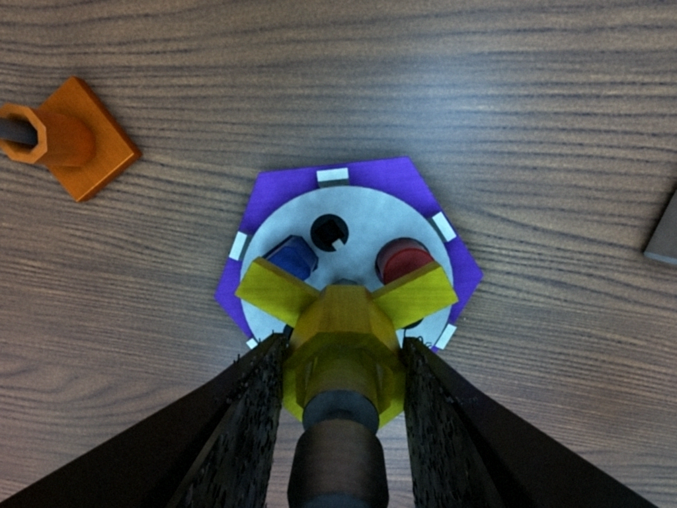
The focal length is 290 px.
Camera distance of the yellow three-armed collar at 344,306?
Approximately 96 millimeters.
I need the actual distance from the yellow three-armed collar at 344,306 to the stand at 79,138, not the on-screen one.
Approximately 172 millimeters.
Report the point-to-point distance between the point at 141,364 and the point at 421,165.
Approximately 238 millimeters.
